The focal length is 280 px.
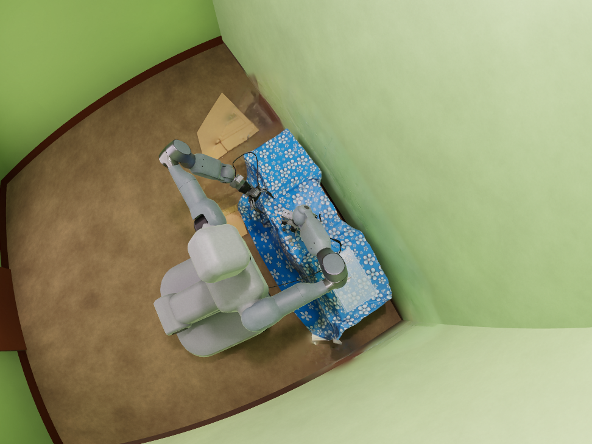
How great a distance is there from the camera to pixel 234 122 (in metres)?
2.11

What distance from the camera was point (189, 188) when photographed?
105.4 centimetres

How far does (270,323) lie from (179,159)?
2.475 ft

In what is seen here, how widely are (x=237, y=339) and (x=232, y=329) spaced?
0.07 metres

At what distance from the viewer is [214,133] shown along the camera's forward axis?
82.00 inches

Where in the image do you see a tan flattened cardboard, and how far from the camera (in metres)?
(217, 133), 2.082 metres

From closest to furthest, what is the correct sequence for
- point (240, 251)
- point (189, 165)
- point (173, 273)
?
point (240, 251)
point (189, 165)
point (173, 273)

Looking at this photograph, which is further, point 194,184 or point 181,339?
point 181,339

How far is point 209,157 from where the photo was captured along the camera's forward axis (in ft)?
4.11

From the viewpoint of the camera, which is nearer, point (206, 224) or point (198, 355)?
point (206, 224)

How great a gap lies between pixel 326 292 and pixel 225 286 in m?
0.37

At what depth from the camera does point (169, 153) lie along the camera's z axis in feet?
3.43

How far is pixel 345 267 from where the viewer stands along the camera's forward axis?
39.61 inches

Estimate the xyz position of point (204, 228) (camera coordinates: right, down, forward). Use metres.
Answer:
(-0.253, 0.019, 0.743)

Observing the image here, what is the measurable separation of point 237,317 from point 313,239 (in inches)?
25.83

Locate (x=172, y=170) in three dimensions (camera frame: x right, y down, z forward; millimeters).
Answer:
(-509, -214, 1055)

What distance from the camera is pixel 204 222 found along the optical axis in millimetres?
1049

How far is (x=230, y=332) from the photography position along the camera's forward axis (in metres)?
1.40
